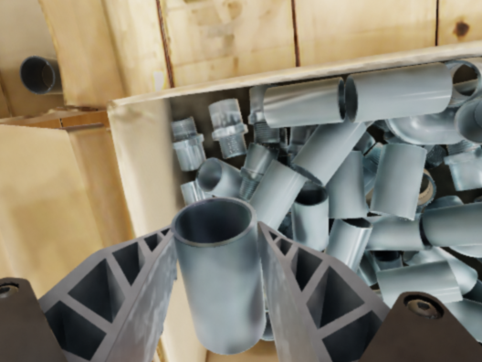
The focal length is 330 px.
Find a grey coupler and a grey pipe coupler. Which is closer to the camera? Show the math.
Grey coupler: pixel (230, 275), depth ≈ 9.8 cm
Grey pipe coupler: pixel (428, 84), depth ≈ 17.3 cm
Comparison: 9.8 < 17.3
Answer: grey coupler
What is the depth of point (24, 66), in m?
0.244
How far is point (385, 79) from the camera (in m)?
0.177
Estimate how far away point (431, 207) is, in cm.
27.0
